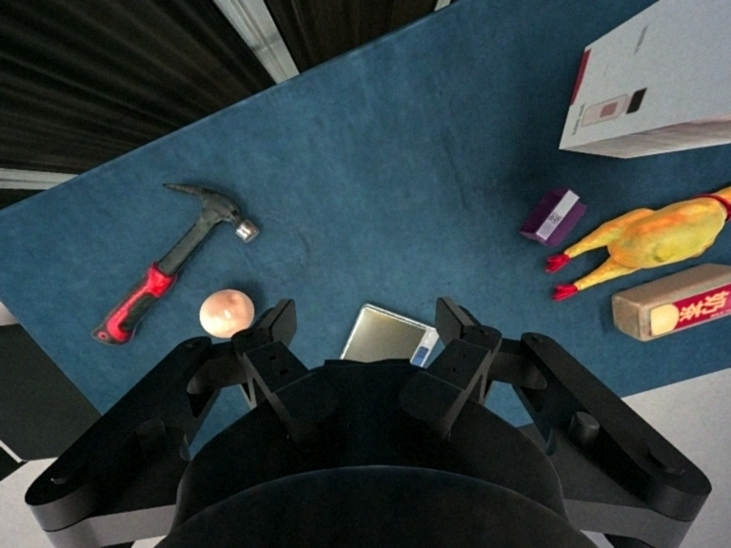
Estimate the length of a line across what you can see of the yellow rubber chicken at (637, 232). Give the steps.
Physical size ≈ 7.1 cm
Edge pixels: (631, 211), (649, 267)
Apparent size = sqrt((649 - 631)^2 + (267 - 211)^2) = 59 px
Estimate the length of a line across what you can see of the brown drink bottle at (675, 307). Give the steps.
Physical size ≈ 7.0 cm
Edge pixels: (666, 276), (682, 329)
Apparent size = sqrt((682 - 666)^2 + (329 - 276)^2) = 55 px
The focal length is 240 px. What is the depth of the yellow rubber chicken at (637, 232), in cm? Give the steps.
Depth = focal length * physical size / apparent size = 240 * 7.1 / 59 = 28.9 cm
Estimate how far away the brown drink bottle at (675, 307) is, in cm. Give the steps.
Depth = focal length * physical size / apparent size = 240 * 7.0 / 55 = 30.5 cm
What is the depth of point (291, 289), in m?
0.343
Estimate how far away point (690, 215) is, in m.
0.270
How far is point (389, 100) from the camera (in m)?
0.278
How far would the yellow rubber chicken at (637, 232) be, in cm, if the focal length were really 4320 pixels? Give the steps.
Depth = focal length * physical size / apparent size = 4320 * 7.1 / 59 = 519.9 cm
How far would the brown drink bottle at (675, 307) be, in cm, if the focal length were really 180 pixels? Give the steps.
Depth = focal length * physical size / apparent size = 180 * 7.0 / 55 = 22.9 cm
